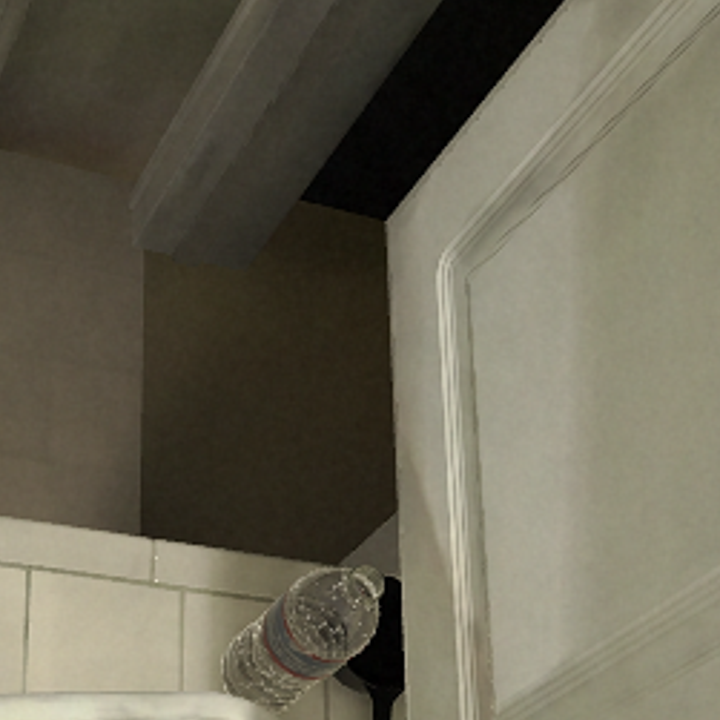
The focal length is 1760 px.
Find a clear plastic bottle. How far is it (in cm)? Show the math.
Pixel: (308, 609)
Opposite edges: (274, 602), (338, 670)
Span in pixels = √((338 − 274)² + (670 − 602)²) = 93 px
Physical span ≈ 6.1 cm
Distance = focal length × physical span ÷ span in pixels = 1760 × 6.1 ÷ 93 = 115.4 cm
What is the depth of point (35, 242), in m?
2.38
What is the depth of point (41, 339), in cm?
233.4
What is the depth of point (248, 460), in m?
2.42
